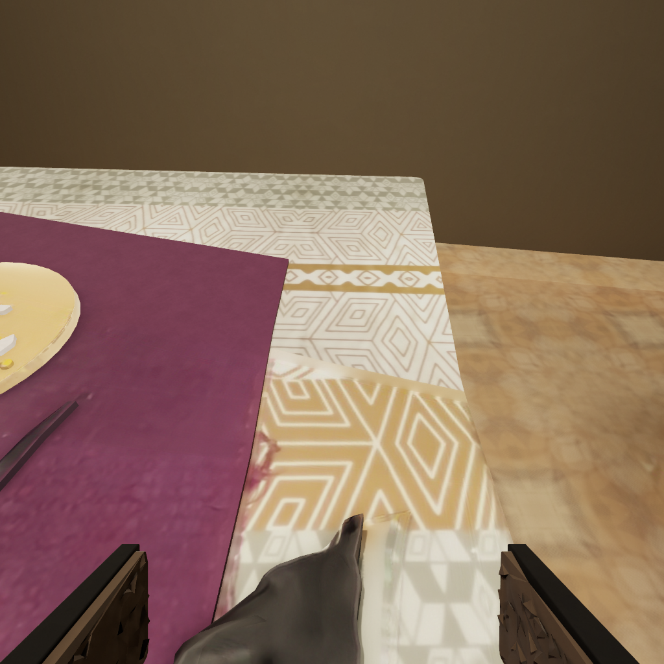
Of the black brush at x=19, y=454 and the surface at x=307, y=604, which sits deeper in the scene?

the black brush at x=19, y=454

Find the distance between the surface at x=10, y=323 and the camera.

about 0.340 meters

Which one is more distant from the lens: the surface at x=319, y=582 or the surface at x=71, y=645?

the surface at x=319, y=582

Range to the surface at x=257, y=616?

about 0.189 meters

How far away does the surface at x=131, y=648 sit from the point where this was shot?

about 0.084 meters

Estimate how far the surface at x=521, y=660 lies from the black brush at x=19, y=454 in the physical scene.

about 0.292 meters

